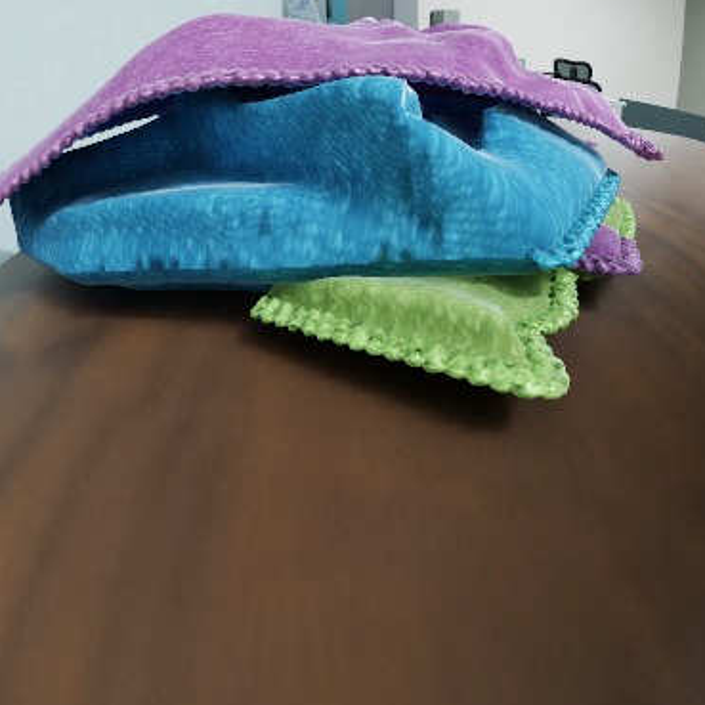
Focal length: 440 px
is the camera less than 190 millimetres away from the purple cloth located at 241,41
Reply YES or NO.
YES
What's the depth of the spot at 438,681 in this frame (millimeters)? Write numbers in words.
Forty-one millimetres
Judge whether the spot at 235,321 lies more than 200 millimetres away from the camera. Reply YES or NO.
NO
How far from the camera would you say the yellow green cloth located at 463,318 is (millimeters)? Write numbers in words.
Seventy-four millimetres
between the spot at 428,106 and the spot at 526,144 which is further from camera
The spot at 428,106
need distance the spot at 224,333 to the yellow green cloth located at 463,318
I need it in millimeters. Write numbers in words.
Sixty millimetres
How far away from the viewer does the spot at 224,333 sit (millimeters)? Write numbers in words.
One hundred six millimetres
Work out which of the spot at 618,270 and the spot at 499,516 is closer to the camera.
The spot at 499,516
